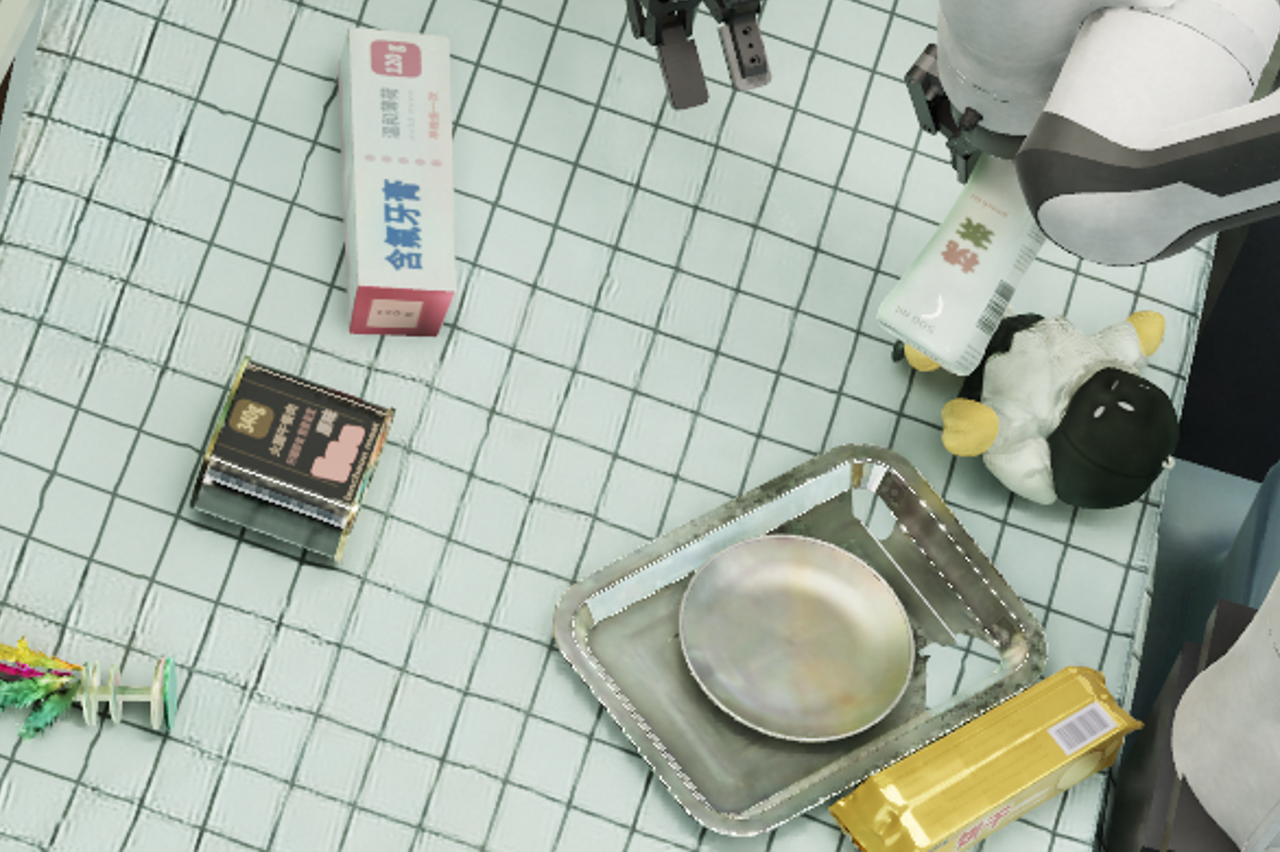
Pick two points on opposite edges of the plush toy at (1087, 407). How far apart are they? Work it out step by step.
Physical size ≈ 13.0 cm
Opposite edges: (950, 401), (1174, 412)
Size in the image = √((1174 − 950)² + (412 − 401)²) = 224 px
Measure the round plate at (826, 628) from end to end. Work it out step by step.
Physical size ≈ 13.2 cm
Opposite edges: (679, 639), (912, 639)
Size in the image = 912 − 679 = 233 px
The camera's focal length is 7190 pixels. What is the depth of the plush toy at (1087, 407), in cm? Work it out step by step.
Distance from the camera = focal length × physical size ÷ size in the image = 7190 × 13.0 ÷ 224 = 417.3 cm
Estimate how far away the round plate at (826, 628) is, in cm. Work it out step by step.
Distance from the camera = focal length × physical size ÷ size in the image = 7190 × 13.2 ÷ 233 = 407.3 cm
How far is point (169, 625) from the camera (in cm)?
393.3
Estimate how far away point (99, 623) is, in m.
3.928
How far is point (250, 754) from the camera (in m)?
3.896
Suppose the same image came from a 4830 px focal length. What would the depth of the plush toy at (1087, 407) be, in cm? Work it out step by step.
Distance from the camera = focal length × physical size ÷ size in the image = 4830 × 13.0 ÷ 224 = 280.3 cm
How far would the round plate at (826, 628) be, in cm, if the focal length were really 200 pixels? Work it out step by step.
Distance from the camera = focal length × physical size ÷ size in the image = 200 × 13.2 ÷ 233 = 11.3 cm
